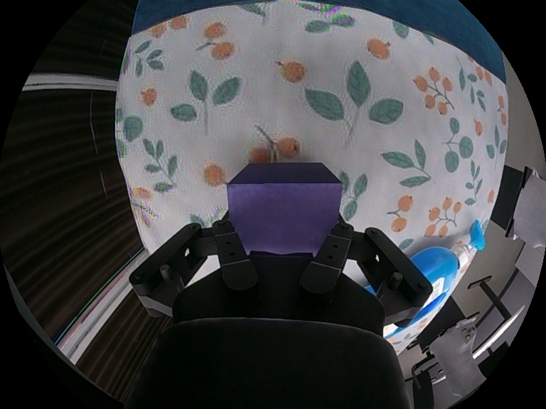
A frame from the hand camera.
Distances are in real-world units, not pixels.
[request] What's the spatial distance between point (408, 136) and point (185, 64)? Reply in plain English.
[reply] My estimate is 25.2 cm.
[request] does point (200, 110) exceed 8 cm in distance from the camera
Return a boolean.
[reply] True
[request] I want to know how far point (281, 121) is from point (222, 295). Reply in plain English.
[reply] 15.7 cm
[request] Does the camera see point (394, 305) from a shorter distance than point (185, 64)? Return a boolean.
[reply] True
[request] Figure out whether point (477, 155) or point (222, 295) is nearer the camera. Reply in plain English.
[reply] Pretty sure it's point (222, 295).
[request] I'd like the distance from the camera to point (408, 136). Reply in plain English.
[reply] 16.1 cm or so.
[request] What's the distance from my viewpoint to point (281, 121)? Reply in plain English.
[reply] About 16.9 cm.
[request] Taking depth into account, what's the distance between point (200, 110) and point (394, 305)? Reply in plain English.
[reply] Somewhere around 21.6 cm.
